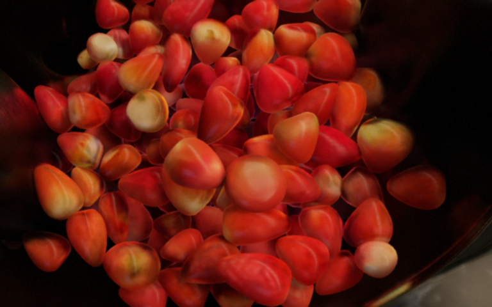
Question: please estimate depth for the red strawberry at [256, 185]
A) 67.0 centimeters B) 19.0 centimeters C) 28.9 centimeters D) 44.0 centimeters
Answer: B) 19.0 centimeters

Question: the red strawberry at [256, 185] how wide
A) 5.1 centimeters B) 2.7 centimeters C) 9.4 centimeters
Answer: B) 2.7 centimeters

